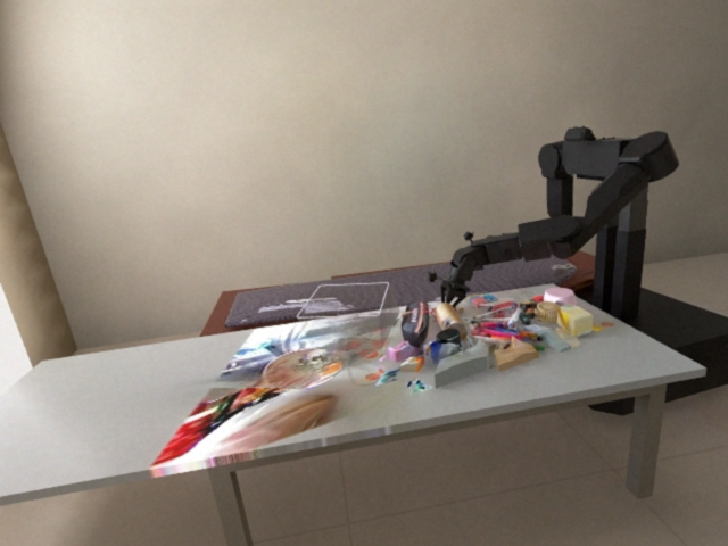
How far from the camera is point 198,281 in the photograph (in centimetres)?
250.6

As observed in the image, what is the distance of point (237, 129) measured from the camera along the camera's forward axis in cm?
230.1

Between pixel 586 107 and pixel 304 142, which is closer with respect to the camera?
pixel 304 142

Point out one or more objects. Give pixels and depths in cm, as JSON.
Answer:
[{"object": "yellow container", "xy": [580, 322], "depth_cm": 120.4}, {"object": "gold cardboard tube", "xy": [446, 319], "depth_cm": 128.4}, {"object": "black pencil case", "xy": [415, 327], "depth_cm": 125.7}]

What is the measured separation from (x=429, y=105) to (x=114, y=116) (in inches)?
65.87

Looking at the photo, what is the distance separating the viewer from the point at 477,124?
2.479 metres

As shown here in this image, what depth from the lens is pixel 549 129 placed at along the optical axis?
100.37 inches

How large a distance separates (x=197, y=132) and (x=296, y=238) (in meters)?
0.770

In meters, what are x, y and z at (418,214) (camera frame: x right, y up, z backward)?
(0.326, 0.354, -2.582)

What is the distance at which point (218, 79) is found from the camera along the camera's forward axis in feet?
7.284

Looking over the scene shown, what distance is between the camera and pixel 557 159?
1.619m

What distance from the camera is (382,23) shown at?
88.83 inches

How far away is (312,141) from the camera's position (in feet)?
7.792

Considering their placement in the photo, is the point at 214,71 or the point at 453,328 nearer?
the point at 453,328

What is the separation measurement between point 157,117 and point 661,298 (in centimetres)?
253.5

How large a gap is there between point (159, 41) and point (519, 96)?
1949 mm

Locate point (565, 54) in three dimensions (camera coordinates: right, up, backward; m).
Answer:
(1.152, 1.249, -2.438)

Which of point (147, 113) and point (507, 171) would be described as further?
point (507, 171)
